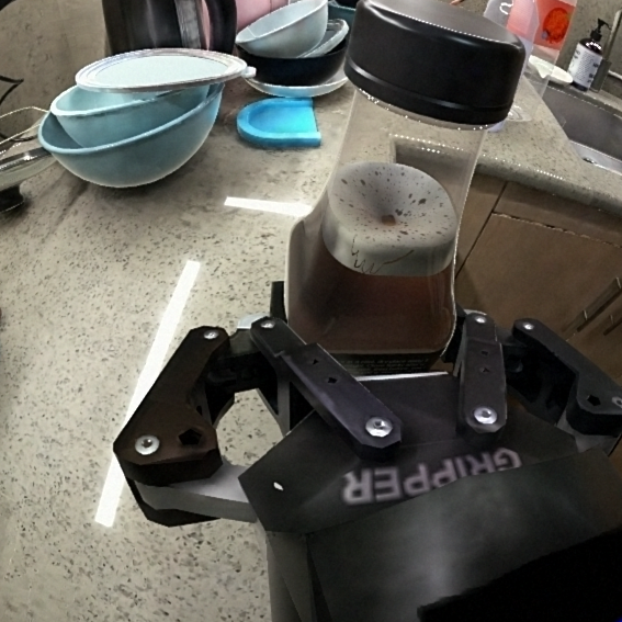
Sideways, where's the large light blue bowl seen at <142, 155> compared to the fingertips?
Left 161 mm

To aim the TCP right at the large light blue bowl seen at <142, 155>, is that up or down in the image?
Up

